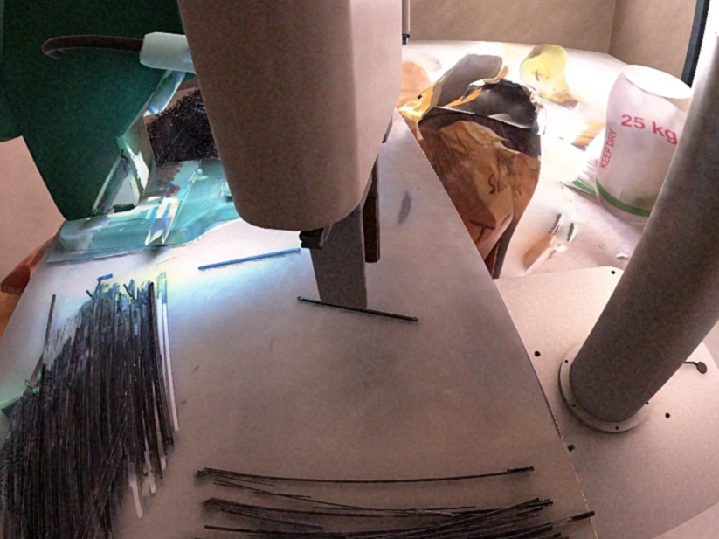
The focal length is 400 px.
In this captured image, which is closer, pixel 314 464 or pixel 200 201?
pixel 314 464

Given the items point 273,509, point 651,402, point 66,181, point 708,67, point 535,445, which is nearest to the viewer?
point 273,509

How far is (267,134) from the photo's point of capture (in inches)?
3.86

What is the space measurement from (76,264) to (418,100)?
1053 mm

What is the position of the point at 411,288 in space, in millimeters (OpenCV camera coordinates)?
(42, 16, 324)

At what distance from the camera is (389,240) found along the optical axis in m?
0.368

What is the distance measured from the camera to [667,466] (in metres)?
0.473

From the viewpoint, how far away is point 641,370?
443 mm

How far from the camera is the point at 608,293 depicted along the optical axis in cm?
75.4

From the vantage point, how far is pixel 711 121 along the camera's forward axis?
25.9 cm

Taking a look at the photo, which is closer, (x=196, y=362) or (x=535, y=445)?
(x=535, y=445)

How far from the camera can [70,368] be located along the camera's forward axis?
24.7 cm

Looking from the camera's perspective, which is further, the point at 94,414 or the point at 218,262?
the point at 218,262

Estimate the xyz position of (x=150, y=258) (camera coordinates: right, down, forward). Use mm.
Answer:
(-212, -11, 368)

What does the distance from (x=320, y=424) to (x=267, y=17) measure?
22.9 centimetres

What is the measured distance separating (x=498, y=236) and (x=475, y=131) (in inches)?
9.65

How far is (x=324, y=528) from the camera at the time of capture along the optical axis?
0.636ft

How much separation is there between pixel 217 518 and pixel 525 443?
0.195m

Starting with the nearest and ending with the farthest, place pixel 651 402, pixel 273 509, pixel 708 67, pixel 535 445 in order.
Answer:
pixel 273 509
pixel 535 445
pixel 708 67
pixel 651 402

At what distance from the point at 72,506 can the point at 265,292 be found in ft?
0.752

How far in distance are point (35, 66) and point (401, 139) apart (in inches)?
17.64

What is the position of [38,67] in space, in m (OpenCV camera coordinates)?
(-0.305, -0.193, 0.259)

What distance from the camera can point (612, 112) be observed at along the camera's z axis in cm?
138.0
